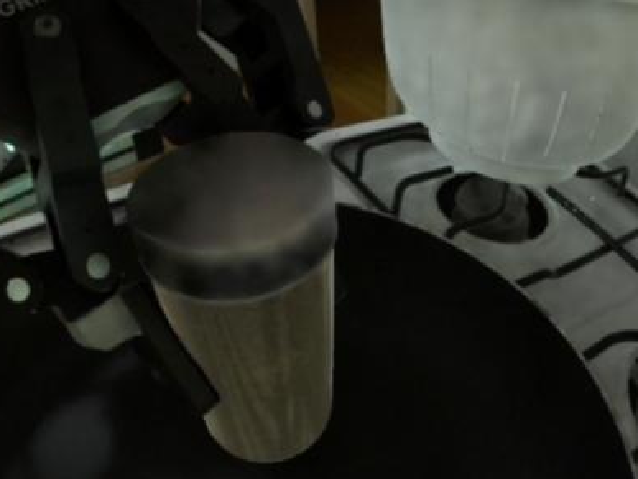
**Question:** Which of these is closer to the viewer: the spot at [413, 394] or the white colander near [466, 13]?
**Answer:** spot at [413, 394]

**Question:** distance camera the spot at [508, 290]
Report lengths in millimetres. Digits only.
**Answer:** 157

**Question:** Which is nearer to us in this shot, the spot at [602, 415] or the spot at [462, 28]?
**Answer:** spot at [602, 415]

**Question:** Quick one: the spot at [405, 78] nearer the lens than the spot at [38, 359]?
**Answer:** No.

